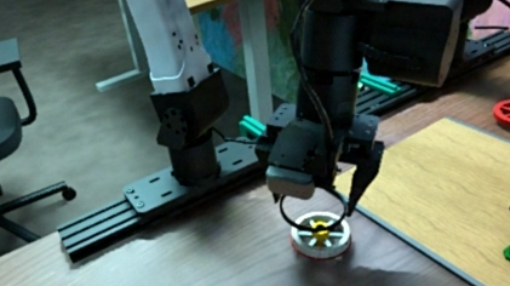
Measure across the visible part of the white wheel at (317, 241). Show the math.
True span ≈ 6.6 cm
Opposite edges: (291, 245), (351, 238)
Apparent span = √((351 - 291)² + (245 - 238)²) = 60 px
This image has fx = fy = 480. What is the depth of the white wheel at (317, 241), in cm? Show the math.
Distance from the camera = focal length · true span / apparent span = 480 · 6.6 / 60 = 52.8 cm
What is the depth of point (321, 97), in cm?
43.4
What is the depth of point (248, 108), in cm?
247.4
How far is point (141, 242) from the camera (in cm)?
60.1
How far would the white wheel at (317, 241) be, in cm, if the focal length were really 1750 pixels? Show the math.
Distance from the camera = focal length · true span / apparent span = 1750 · 6.6 / 60 = 192.5 cm
